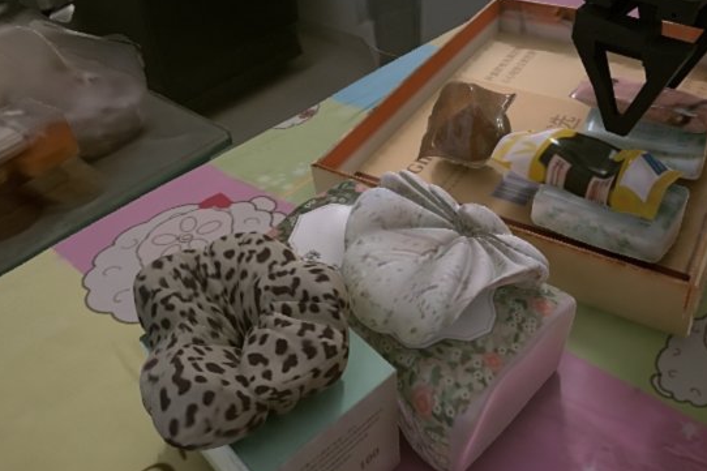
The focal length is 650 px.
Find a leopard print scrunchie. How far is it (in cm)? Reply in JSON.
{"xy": [225, 360], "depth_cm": 23.7}
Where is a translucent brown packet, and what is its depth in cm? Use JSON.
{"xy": [480, 110], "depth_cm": 41.9}
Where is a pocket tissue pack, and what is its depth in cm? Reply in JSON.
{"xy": [638, 240], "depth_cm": 36.8}
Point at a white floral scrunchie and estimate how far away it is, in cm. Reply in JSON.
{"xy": [421, 236], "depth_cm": 29.4}
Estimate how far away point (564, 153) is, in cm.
38.7
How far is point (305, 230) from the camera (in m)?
0.34
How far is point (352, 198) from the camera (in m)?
0.35
